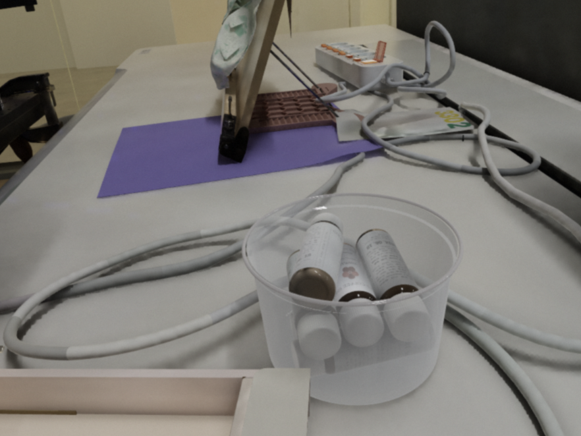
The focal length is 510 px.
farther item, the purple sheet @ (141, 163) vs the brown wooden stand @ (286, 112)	The brown wooden stand.
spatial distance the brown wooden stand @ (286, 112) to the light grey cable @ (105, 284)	431 mm.
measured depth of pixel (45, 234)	470 mm.
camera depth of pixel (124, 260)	403 mm.
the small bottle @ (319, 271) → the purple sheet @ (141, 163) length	424 mm.
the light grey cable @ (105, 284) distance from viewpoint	378 mm.
